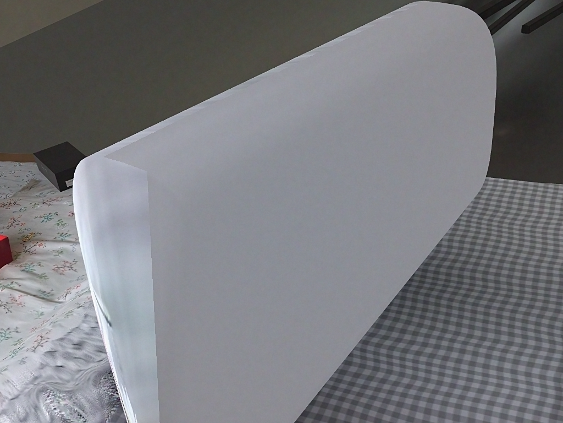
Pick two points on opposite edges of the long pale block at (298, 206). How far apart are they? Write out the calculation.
True size: about 43.5 cm
Opposite edges: (240, 83), (361, 338)
Size in pixels = sqrt((361 - 240)^2 + (338 - 83)^2) = 282 px
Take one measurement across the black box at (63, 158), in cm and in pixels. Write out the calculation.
True size: about 10.9 cm
Opposite edges: (45, 177), (75, 147)
Size in pixels = sqrt((75 - 45)^2 + (177 - 147)^2) = 42 px
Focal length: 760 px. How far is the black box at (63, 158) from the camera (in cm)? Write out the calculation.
Depth = focal length * true size / size in pixels = 760 * 10.9 / 42 = 197.2 cm
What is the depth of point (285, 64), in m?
1.221
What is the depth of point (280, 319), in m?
0.987
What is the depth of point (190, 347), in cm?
87.0
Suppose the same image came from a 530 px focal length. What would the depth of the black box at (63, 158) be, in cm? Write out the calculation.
Depth = focal length * true size / size in pixels = 530 * 10.9 / 42 = 137.5 cm
